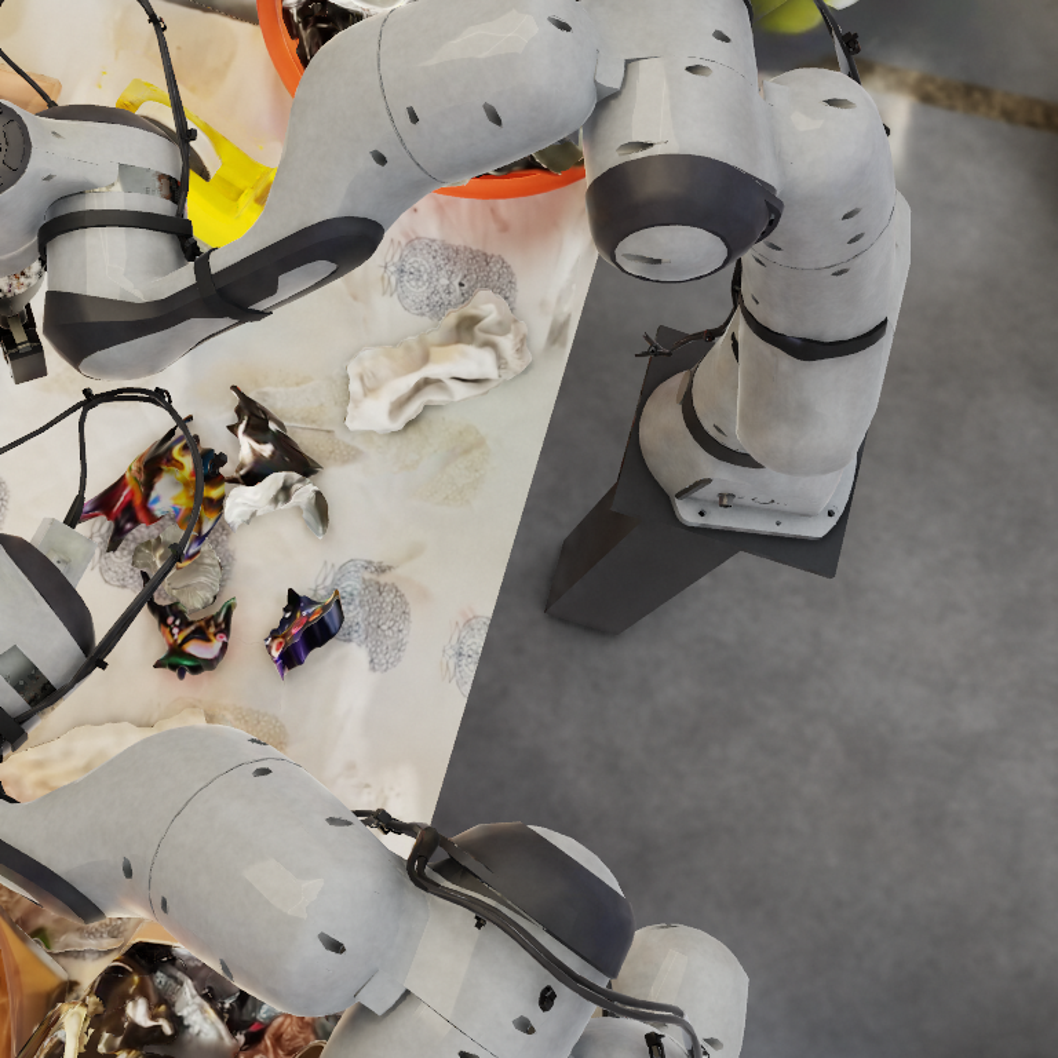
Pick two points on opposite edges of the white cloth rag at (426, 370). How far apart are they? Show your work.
Physical span: about 19.7 cm
Opposite edges: (347, 412), (520, 321)
Span in pixels = sqrt((520 - 347)^2 + (412 - 321)^2) = 195 px
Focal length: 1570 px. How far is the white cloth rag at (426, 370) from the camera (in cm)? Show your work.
Depth = focal length * physical span / span in pixels = 1570 * 19.7 / 195 = 158.6 cm
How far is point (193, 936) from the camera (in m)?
0.784
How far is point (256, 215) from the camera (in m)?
1.460
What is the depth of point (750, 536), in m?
1.555
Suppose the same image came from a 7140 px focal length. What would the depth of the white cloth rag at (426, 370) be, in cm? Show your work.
Depth = focal length * physical span / span in pixels = 7140 * 19.7 / 195 = 721.3 cm
